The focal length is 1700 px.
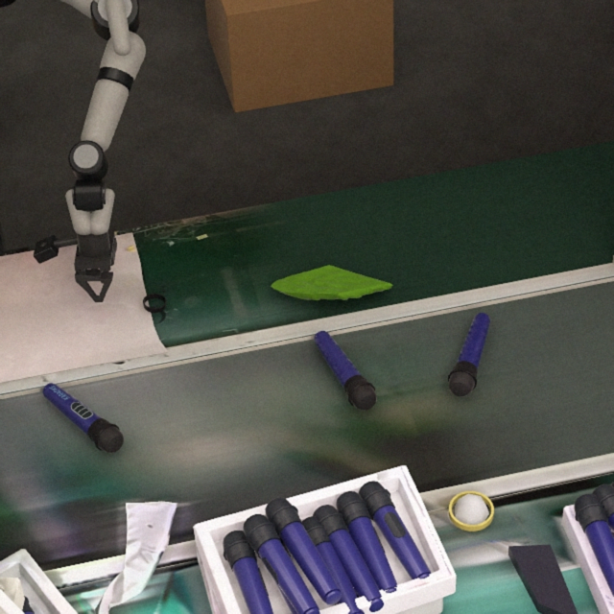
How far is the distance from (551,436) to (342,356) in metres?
0.395

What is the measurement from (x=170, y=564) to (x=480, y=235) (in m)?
0.958

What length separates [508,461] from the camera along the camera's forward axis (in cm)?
288.0

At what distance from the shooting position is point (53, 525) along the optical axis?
2.818 meters

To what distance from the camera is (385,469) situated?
287.9 centimetres

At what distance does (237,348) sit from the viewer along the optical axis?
3.090 metres

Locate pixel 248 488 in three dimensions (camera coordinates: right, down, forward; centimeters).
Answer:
(-9.8, 30.7, 285.9)

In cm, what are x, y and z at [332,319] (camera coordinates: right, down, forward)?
(4.7, 2.4, 313.5)

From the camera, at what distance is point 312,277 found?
318.6 cm

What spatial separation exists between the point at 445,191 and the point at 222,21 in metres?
1.533

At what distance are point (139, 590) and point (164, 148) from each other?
222.5 cm

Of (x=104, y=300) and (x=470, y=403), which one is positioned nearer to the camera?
(x=470, y=403)

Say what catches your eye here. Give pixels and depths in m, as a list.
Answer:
- blue microphone (90, 420): 2.928 m
- full white tray (395, 567): 2.652 m
- white crumpled strip (145, 542): 2.773 m

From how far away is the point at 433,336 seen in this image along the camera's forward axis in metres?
3.108

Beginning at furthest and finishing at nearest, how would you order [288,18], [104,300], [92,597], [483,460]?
[288,18], [104,300], [483,460], [92,597]

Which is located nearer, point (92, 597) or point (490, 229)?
point (92, 597)

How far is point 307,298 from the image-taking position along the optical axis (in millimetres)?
3149

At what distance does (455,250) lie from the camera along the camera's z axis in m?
3.262
